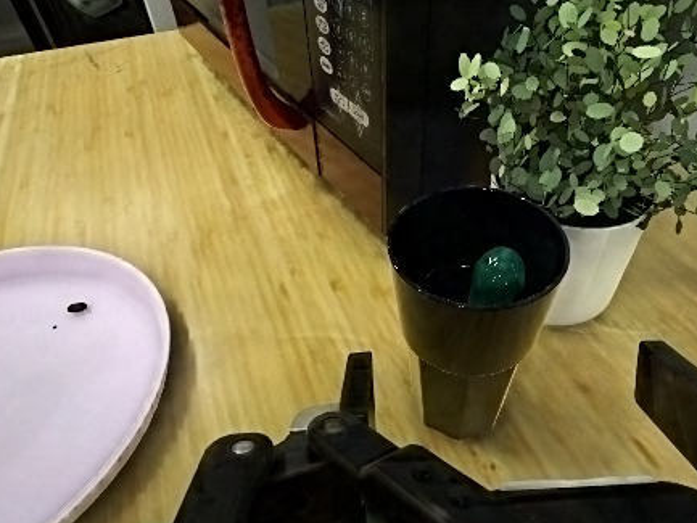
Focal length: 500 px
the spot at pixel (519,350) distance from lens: 0.211 m
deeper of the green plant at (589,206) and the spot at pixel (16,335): The spot at pixel (16,335)
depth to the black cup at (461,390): 0.236 m
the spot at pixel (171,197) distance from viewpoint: 0.477 m
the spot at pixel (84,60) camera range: 0.717 m
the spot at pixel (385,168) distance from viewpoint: 0.332 m
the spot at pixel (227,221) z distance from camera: 0.445 m
